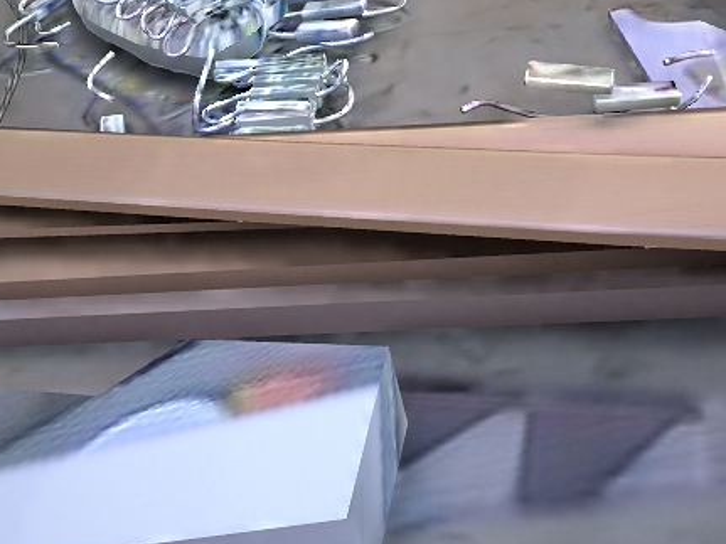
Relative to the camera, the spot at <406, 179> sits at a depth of 13.4 inches.
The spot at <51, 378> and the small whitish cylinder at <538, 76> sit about 6.4 inches from each other.
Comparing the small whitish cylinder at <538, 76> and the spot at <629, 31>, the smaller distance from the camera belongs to the small whitish cylinder at <538, 76>.
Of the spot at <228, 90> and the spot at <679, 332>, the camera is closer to the spot at <679, 332>.
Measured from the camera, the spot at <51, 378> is 14.1 inches away.
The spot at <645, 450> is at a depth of 11.7 inches.
